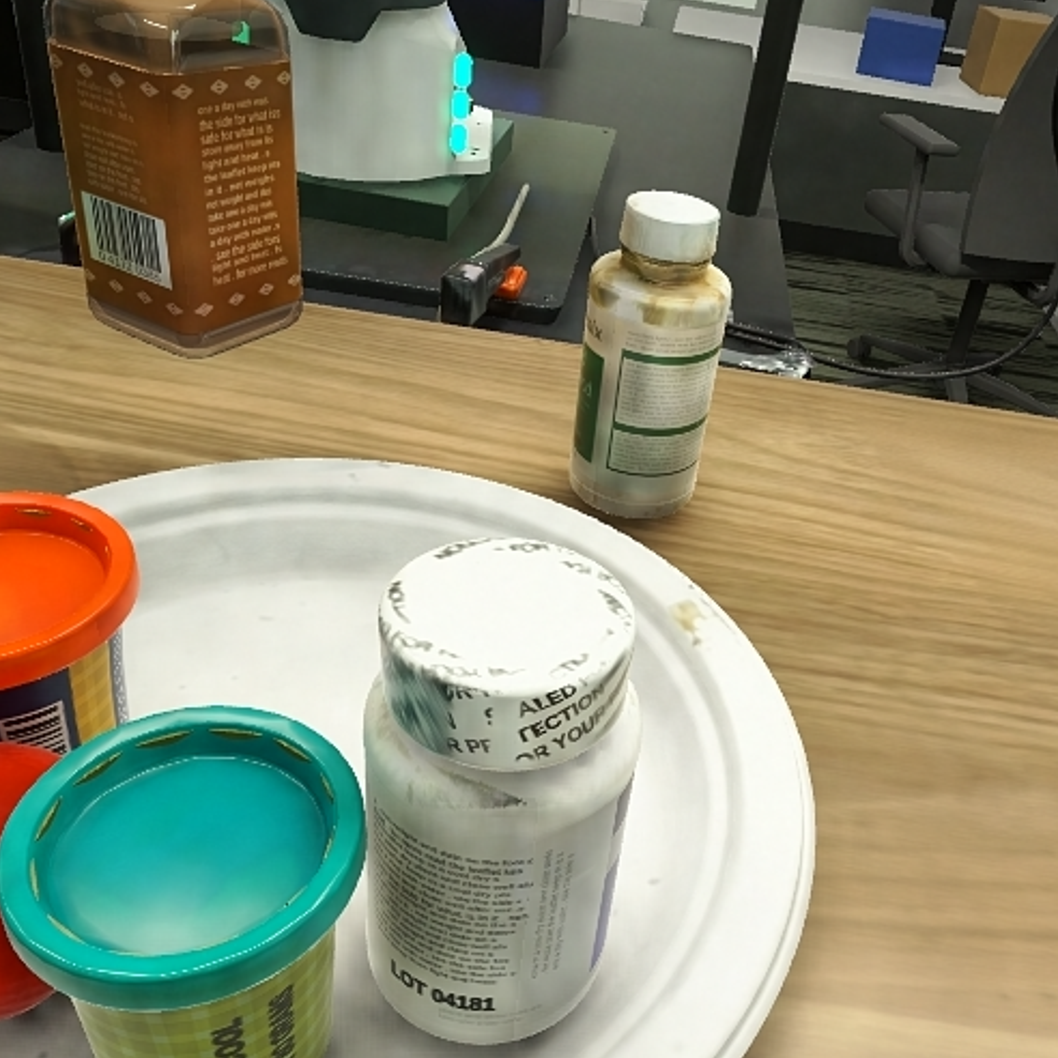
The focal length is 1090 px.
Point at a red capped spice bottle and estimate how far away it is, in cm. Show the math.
Position in the image: (132, 78)
Edges: (66, 165), (294, 149)
Apparent size = sqrt((294 - 66)**2 + (165 - 149)**2) = 229 px
Actual size ~ 5.5 cm
Distance from the camera = focal length * actual size / apparent size = 1090 * 5.5 / 229 = 26.2 cm
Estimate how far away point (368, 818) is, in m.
0.180
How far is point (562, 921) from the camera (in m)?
0.181
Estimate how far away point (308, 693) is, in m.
0.261
